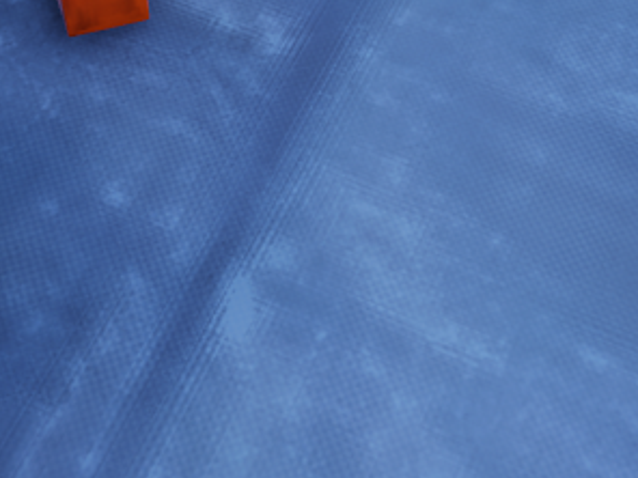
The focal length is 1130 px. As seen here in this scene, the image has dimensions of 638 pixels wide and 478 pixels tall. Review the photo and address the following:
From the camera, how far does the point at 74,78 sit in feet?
1.091

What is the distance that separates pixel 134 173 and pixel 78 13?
0.177 feet

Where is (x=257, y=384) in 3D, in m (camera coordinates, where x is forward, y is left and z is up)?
(0.288, 0.016, -0.037)

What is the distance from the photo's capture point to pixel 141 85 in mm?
333

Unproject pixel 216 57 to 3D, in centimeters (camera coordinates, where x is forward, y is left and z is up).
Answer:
(34.0, 3.1, 5.5)

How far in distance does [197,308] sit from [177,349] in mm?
13

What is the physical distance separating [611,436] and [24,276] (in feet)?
0.515

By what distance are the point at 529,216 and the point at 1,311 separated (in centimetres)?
14.6

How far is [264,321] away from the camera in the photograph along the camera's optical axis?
29.6cm

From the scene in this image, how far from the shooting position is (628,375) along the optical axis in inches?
11.60

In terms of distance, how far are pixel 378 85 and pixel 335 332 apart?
0.083 meters

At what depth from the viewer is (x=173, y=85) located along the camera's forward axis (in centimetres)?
33.3

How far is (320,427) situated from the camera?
0.283 m

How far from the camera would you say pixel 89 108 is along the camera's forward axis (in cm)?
32.7

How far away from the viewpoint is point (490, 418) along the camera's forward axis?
11.28 inches

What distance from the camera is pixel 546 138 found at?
331mm

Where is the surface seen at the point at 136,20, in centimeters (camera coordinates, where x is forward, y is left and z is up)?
(34.3, 5.6, 6.7)
